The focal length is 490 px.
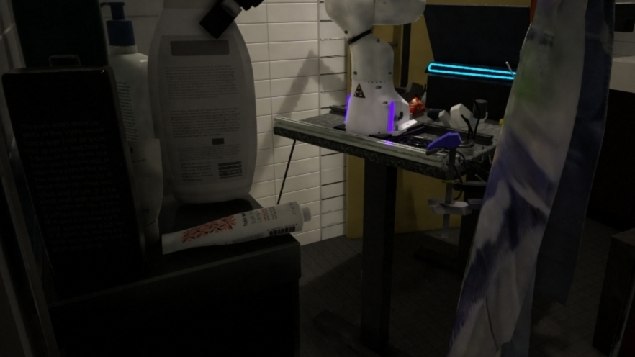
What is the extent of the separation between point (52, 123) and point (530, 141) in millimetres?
559

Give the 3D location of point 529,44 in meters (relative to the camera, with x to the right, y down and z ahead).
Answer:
(0.279, -0.176, 0.634)

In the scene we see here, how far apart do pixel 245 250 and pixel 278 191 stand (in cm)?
177.9

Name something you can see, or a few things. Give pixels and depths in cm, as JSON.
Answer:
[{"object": "white lotion bottle", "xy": [194, 145], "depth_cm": 49.8}, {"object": "white tube", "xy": [261, 220], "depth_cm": 44.0}, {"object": "black shower gel bottle", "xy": [75, 126], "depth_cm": 35.2}]

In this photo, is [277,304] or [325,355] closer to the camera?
[277,304]

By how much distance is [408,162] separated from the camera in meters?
1.178

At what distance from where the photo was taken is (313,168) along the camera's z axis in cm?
226.0

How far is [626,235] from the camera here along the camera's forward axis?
4.882ft

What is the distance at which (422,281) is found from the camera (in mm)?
2060

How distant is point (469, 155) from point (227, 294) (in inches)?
36.34

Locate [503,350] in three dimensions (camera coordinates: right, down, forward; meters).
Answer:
(0.350, 0.323, 0.900)

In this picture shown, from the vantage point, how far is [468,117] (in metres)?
1.393

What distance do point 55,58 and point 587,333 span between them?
1.895m

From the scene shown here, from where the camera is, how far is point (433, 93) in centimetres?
168.8

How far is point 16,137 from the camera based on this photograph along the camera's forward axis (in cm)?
34.7

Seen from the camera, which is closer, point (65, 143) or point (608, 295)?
point (65, 143)

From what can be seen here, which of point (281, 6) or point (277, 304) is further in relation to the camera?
point (281, 6)

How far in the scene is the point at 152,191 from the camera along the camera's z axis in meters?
0.441
